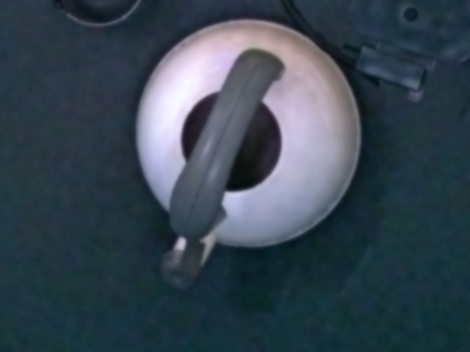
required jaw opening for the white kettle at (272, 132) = 4.7 inches
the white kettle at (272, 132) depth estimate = 33.4 inches
